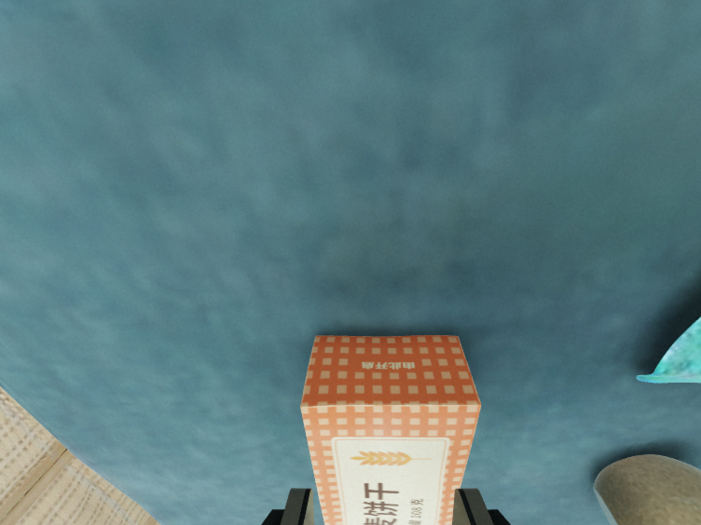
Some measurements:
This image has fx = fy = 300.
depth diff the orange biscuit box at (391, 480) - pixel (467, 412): 1.2 inches
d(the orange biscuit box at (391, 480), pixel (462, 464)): 1.7 inches
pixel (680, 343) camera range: 5.9 inches
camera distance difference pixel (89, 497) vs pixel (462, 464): 23.6 inches
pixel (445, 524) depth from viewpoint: 7.5 inches
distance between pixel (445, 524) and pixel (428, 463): 2.9 inches
